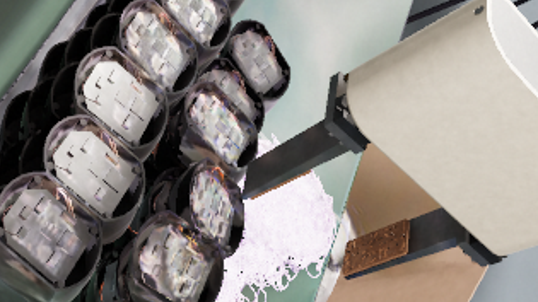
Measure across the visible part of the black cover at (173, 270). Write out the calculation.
Actual span ≈ 7.5 cm
Edge pixels: (133, 244), (216, 299)
Span in the image = √((216 − 133)² + (299 − 244)²) = 100 px
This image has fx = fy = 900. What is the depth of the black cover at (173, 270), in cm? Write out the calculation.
Depth = focal length × actual span / span in the image = 900 × 7.5 / 100 = 67.5 cm
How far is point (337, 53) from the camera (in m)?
1.137
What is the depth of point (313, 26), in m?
1.116
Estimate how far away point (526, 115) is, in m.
0.415
